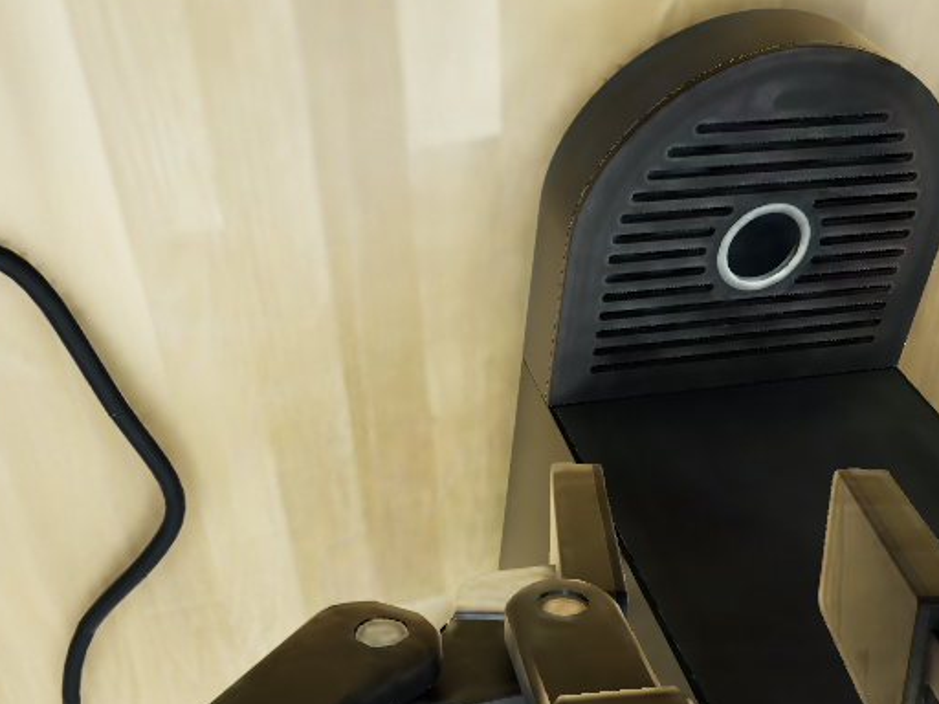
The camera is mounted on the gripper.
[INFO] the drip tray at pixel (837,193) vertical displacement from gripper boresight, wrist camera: 10 millimetres up
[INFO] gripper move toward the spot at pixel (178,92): 114 millimetres left; 41 millimetres up; 166 millimetres forward
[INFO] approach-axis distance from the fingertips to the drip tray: 200 millimetres
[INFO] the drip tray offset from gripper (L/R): 65 millimetres right
